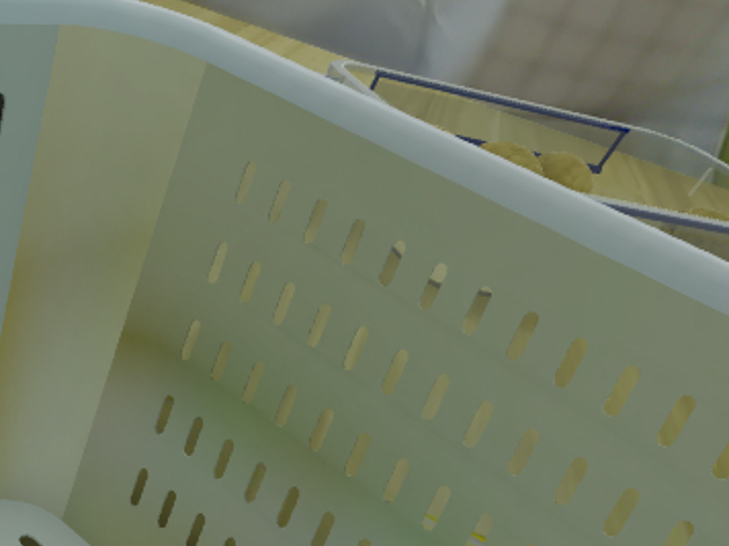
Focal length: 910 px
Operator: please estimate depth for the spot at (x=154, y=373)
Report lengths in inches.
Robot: Roughly 6.9 inches from the viewpoint.
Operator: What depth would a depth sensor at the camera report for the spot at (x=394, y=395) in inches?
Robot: It's roughly 6.3 inches from the lens.
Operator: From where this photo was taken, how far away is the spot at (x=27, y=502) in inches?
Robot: 7.1 inches from the camera.
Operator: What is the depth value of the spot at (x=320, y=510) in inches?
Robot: About 6.3 inches from the camera.
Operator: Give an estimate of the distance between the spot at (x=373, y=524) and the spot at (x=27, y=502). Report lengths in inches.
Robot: 3.0 inches or so.
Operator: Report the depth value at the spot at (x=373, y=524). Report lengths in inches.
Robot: 6.2 inches.
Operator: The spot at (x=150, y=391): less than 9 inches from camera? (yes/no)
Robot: Yes.
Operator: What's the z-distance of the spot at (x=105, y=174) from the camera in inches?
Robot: It's about 7.1 inches away.
